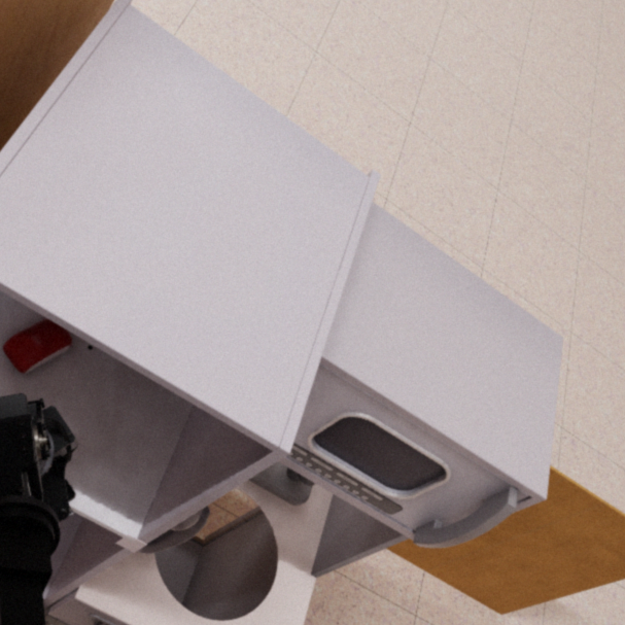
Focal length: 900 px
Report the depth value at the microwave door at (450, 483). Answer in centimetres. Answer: 78.1 cm
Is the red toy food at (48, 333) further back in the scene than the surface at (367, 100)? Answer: no
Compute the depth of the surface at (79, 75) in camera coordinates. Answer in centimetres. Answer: 64.5 cm
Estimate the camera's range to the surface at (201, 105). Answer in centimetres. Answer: 69.9 cm
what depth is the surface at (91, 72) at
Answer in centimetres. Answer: 65.2 cm
